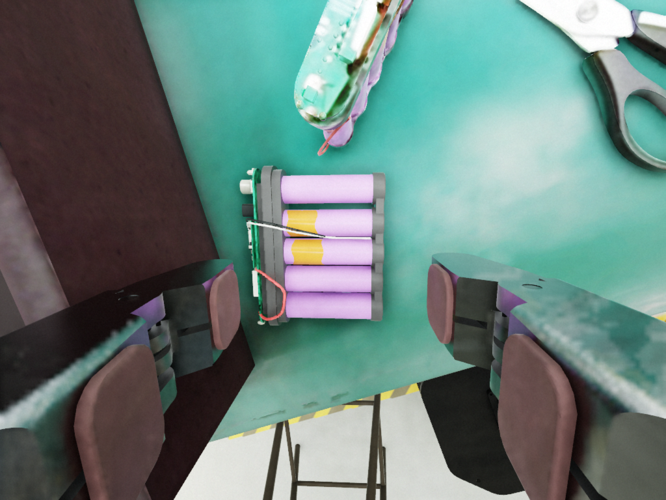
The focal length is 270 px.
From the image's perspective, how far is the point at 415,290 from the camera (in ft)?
0.684

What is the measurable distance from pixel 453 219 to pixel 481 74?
0.317ft

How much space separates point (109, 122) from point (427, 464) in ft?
4.636

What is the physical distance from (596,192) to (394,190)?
0.451ft

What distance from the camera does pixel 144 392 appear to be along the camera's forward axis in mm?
61

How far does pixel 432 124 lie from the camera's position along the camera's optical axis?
0.620 feet

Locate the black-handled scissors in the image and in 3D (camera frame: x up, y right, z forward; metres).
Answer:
[585, 26], at (0.136, 0.154, 0.166)

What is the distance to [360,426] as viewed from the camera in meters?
1.085

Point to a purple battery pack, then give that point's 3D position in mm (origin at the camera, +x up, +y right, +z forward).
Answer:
(269, 212), at (25, -42, 182)

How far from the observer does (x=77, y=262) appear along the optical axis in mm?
108

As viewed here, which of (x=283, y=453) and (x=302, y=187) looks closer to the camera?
(x=302, y=187)

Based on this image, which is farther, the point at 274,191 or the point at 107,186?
the point at 274,191

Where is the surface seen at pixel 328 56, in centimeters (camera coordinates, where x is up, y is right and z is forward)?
(7.5, -0.2, 10.6)

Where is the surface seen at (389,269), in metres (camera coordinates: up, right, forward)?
(-0.015, 0.043, 0.207)

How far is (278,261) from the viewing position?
0.189 m

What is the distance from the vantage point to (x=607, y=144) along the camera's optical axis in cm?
18.3

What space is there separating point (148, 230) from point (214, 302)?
0.078 meters

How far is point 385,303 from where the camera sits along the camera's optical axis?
0.212 metres
